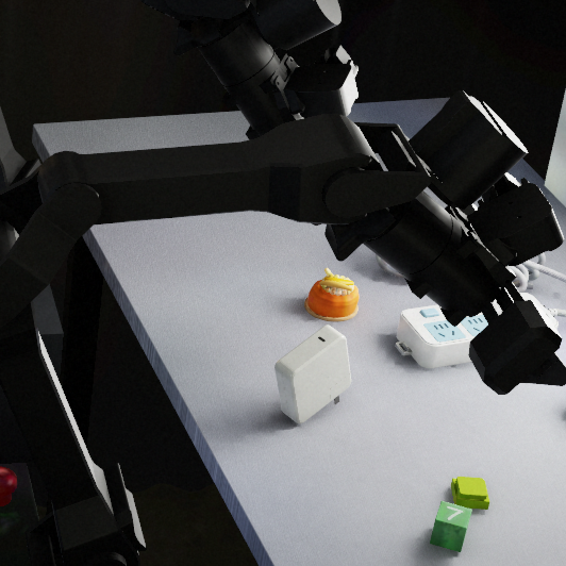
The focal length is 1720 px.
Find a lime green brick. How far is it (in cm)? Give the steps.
Position in the image: (469, 489)
Opposite edges: (452, 493), (488, 493)
Apparent size = 488 − 452 = 36 px
True size ≈ 3.3 cm
Depth = focal length × true size / apparent size = 1720 × 3.3 / 36 = 157.7 cm
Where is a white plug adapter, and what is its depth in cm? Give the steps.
Position in the image: (310, 370)
Opposite edges: (280, 402), (347, 351)
Apparent size = √((347 − 280)² + (402 − 351)²) = 84 px
True size ≈ 8.0 cm
Depth = focal length × true size / apparent size = 1720 × 8.0 / 84 = 163.8 cm
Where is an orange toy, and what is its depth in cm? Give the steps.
Position in the image: (325, 299)
Opposite edges: (311, 288), (358, 310)
Apparent size = √((358 − 311)² + (310 − 288)²) = 52 px
True size ≈ 5.9 cm
Depth = focal length × true size / apparent size = 1720 × 5.9 / 52 = 195.2 cm
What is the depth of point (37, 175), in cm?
116.0
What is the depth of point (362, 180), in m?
1.16
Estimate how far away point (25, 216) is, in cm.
119.4
